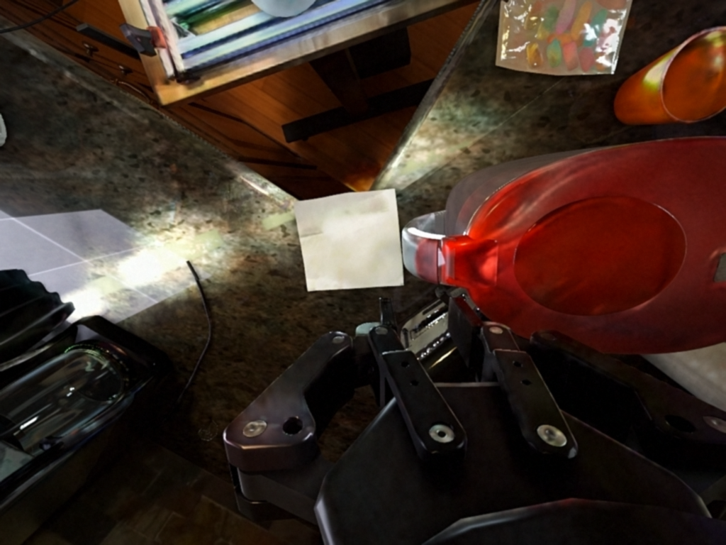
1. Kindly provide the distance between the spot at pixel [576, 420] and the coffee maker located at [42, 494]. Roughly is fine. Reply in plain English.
From the spot at pixel [576, 420] to the coffee maker located at [42, 494] it is 27 inches.
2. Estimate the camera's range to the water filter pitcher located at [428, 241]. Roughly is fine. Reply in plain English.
From the lens, the water filter pitcher located at [428, 241] is about 8 inches away.
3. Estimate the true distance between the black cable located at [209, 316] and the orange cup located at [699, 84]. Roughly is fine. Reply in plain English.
The 3D distance between the black cable located at [209, 316] and the orange cup located at [699, 84] comes to 29 inches.
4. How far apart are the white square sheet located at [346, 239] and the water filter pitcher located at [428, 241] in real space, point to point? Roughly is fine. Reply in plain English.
The vector from the white square sheet located at [346, 239] to the water filter pitcher located at [428, 241] has a length of 10 inches.
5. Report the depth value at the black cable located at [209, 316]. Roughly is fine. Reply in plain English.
The camera depth at the black cable located at [209, 316] is 21 inches.
